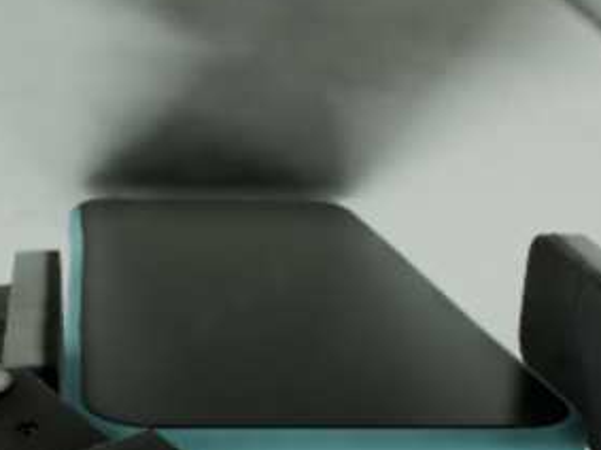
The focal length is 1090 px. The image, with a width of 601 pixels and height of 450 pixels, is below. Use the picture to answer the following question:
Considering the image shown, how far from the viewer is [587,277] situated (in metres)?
0.15

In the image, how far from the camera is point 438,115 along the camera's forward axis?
242 millimetres

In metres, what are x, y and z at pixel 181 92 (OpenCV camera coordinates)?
(-0.024, -0.027, 0.219)

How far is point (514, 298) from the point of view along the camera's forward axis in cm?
38.2

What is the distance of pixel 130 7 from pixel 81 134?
5.3 centimetres

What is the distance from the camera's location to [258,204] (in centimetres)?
26.8

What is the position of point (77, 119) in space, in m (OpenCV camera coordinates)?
(-0.047, -0.022, 0.226)

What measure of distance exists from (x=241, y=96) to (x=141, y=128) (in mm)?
25

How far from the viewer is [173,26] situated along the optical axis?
19.6 cm

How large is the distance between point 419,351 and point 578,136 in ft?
0.34

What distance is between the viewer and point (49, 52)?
19.9cm

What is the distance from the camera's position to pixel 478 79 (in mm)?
227

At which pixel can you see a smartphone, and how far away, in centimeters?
[389,368], 16.2 centimeters

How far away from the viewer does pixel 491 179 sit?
279 millimetres

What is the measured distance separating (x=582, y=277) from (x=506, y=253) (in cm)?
18.3
